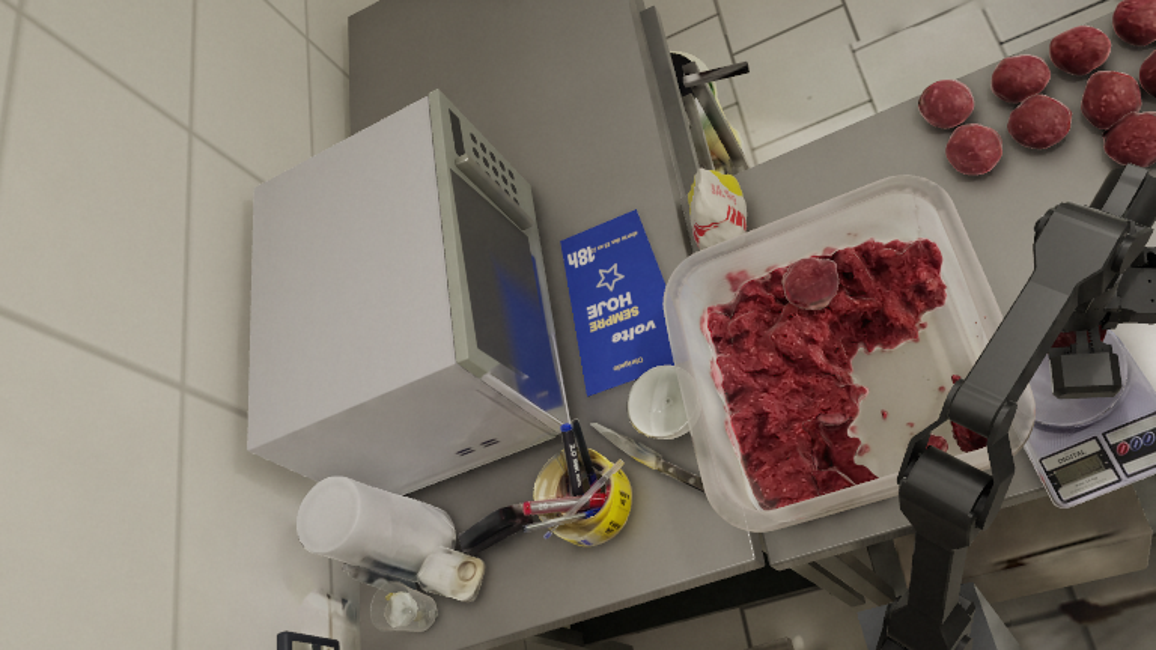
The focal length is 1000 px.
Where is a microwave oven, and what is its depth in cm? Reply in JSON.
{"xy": [346, 348], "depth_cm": 131.7}
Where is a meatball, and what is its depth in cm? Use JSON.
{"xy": [1018, 75], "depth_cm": 133.5}
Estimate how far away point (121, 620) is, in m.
1.116
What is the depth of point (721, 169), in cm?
250.0
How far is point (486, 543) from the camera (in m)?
1.409
